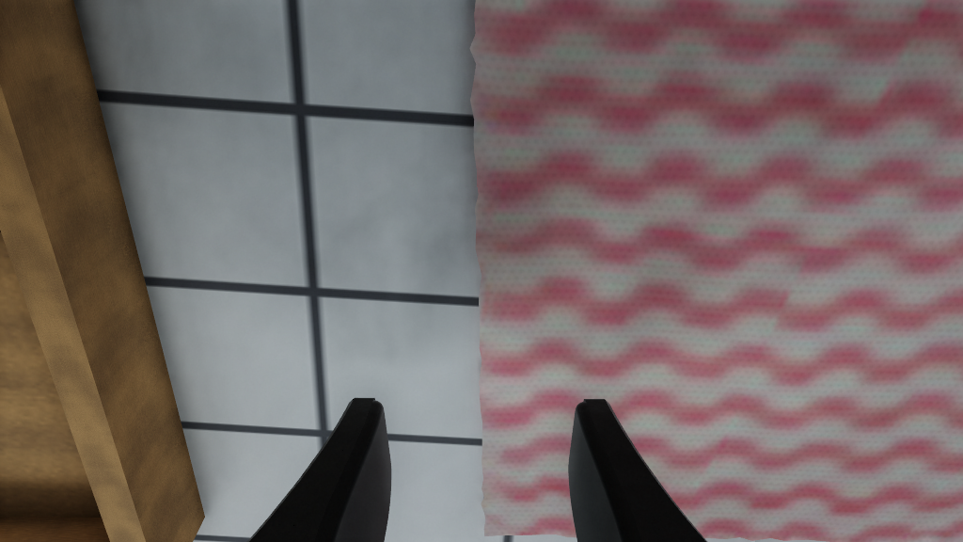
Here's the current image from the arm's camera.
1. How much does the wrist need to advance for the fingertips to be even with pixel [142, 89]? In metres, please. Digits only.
0.027
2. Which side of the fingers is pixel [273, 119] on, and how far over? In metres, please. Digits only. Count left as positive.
+0.040
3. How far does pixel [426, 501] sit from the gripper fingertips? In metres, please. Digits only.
0.048
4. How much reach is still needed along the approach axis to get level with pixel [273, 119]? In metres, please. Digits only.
0.026
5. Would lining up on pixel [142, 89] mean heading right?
no
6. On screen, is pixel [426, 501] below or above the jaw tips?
below
